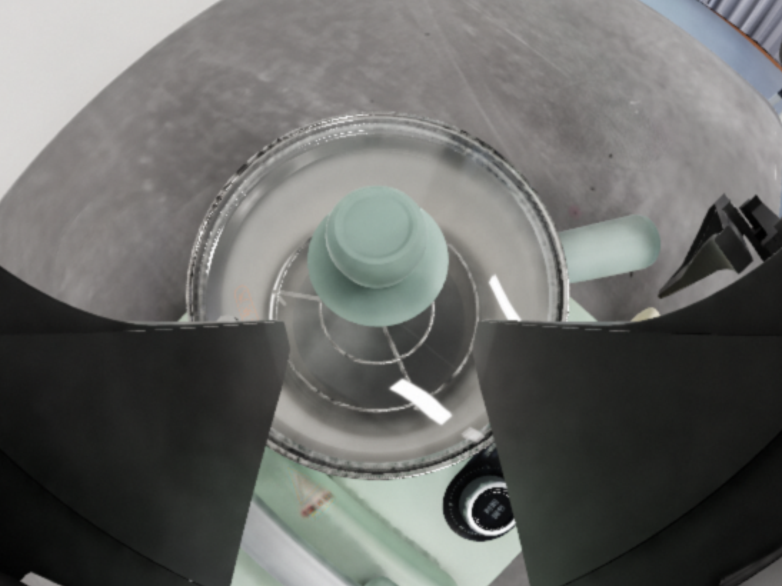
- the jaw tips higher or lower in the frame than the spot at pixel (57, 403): higher
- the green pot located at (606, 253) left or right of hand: right
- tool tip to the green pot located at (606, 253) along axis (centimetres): 7
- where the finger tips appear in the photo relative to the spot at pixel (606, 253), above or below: below
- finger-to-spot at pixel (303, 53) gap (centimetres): 39
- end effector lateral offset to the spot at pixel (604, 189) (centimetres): 21 to the right
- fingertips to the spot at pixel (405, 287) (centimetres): 3
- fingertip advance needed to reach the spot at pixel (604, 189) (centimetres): 24
